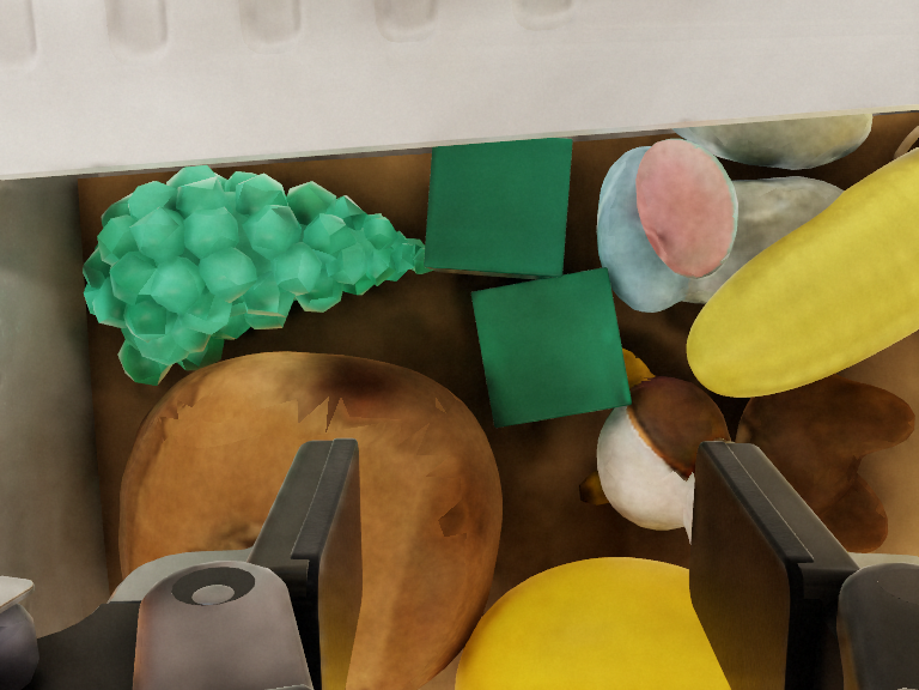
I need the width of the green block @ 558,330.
Something like 2.9 cm.

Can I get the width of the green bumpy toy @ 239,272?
About 3.7 cm, judging by the image.

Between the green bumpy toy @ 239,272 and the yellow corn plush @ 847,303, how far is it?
The distance is about 12.1 cm.

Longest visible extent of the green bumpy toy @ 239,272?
It measures roughly 6.0 cm.

